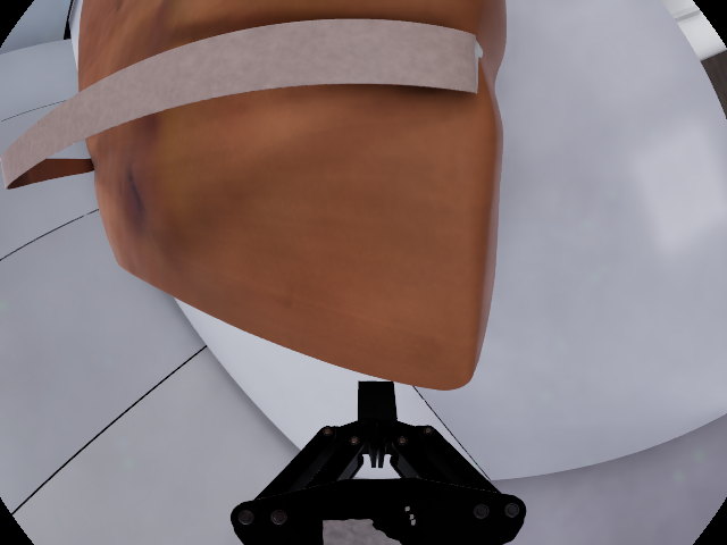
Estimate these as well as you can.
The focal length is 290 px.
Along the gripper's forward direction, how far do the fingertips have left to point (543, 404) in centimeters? Approximately 6.1 centimeters.
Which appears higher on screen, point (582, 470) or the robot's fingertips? The robot's fingertips.
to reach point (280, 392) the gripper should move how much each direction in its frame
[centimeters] 15.1 centimeters to the left, 29.8 centimeters down and 23.2 centimeters forward.
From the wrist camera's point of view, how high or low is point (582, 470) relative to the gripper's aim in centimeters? 23.4 centimeters down.
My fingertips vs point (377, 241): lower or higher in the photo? Lower.
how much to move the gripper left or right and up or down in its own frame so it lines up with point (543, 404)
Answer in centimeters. 17.7 centimeters to the right and 12.5 centimeters down.
